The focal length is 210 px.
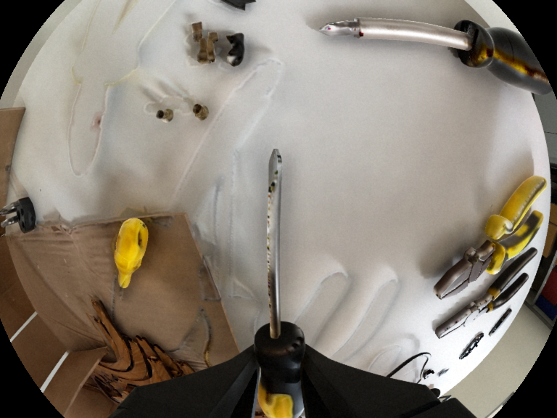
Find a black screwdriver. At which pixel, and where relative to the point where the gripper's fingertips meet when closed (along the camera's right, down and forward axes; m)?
(360, 31), offset (0.031, -0.145, -0.035)

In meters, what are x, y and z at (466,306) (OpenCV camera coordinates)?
(0.159, 0.082, 0.108)

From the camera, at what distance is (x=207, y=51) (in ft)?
0.200

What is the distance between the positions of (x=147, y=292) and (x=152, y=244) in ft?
0.119

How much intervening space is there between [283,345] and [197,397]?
4.8cm

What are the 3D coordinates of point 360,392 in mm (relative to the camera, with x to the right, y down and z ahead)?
(19, 42, 31)

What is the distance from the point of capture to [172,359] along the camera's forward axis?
0.389 ft

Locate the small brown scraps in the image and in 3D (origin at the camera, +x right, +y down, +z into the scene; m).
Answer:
(207,51), at (-0.028, -0.061, 0.061)

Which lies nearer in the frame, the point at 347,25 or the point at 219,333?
the point at 347,25

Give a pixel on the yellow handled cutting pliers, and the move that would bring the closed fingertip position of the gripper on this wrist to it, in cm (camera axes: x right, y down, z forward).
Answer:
[474, 260], offset (11.7, -4.4, -0.9)

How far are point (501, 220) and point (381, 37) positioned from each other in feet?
0.414

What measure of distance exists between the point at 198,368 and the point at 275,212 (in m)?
0.151

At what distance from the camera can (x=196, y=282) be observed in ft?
0.302

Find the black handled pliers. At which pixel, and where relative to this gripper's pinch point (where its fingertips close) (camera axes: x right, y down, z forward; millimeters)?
[473,312], offset (163, 11, 12)

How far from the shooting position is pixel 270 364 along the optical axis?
0.066 meters

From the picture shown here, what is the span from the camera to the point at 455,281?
3.28 inches

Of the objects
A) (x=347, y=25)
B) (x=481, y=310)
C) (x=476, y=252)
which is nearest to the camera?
(x=347, y=25)

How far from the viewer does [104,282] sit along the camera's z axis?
0.095 m

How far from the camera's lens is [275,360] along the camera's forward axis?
0.216 ft

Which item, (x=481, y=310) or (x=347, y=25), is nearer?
(x=347, y=25)

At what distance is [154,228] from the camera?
0.273 feet
